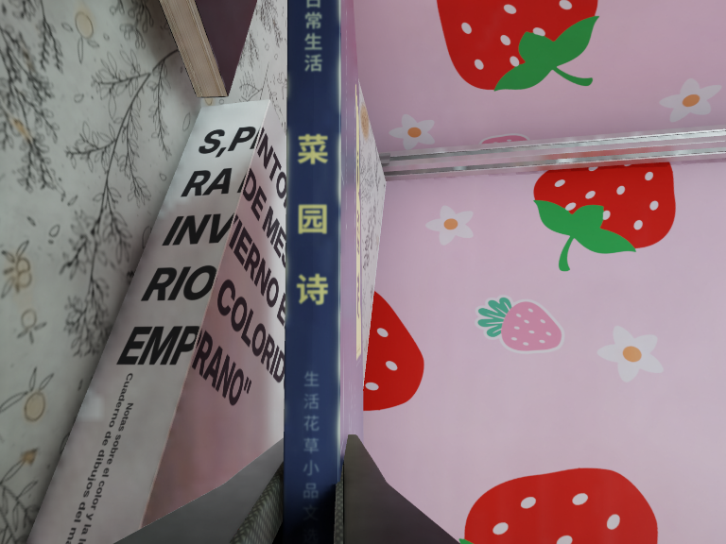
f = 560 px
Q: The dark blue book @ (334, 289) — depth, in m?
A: The distance between the lens and the dark blue book @ (334, 289) is 0.096 m.
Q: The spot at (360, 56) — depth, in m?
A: The distance between the lens and the spot at (360, 56) is 0.677 m.
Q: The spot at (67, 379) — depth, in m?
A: The distance between the lens and the spot at (67, 379) is 0.191 m.
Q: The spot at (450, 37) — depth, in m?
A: The distance between the lens and the spot at (450, 37) is 0.643 m.
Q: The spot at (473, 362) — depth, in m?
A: The distance between the lens and the spot at (473, 362) is 0.629 m.
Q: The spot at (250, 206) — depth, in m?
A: The distance between the lens and the spot at (250, 206) is 0.248 m.
